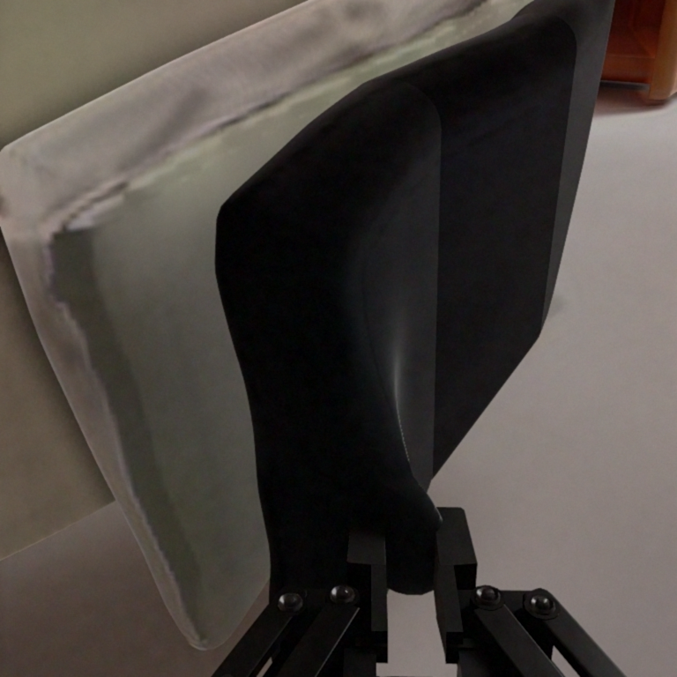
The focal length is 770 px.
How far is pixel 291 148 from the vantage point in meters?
0.17

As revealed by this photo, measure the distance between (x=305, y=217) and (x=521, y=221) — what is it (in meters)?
0.16

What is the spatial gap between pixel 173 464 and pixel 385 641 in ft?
0.29

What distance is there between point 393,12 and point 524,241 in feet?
0.33

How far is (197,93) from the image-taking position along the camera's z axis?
186 mm

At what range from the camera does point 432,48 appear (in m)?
0.27

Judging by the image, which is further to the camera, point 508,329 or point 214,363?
point 508,329

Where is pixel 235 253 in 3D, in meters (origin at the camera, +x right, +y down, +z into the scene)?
(-0.020, -0.017, 0.149)

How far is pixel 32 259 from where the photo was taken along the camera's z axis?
0.17 m

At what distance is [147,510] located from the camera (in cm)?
21.3

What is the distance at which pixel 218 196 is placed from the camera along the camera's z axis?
198 mm

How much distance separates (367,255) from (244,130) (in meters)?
0.06

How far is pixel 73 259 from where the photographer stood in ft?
0.55

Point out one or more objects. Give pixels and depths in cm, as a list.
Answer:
- folded black shirt (458, 198): 23.3 cm

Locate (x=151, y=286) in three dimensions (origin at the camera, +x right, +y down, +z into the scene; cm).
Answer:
(-4.5, -1.3, 18.6)

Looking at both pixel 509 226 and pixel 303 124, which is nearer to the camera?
pixel 303 124

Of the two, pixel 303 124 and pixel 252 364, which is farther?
pixel 303 124

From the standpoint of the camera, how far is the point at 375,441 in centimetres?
17.0
